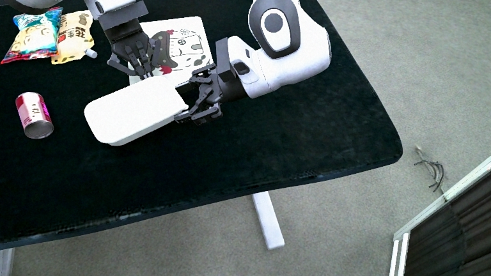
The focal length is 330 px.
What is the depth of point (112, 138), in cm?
63.6
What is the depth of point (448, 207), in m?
1.001
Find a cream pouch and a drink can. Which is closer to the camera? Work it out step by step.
Cream pouch: at (69, 40), depth ≈ 83.2 cm
Drink can: at (42, 128), depth ≈ 67.1 cm
Depths: 67.1 < 83.2
Closer to the camera: drink can
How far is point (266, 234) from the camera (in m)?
1.304
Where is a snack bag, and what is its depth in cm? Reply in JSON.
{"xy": [42, 43], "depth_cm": 80.7}
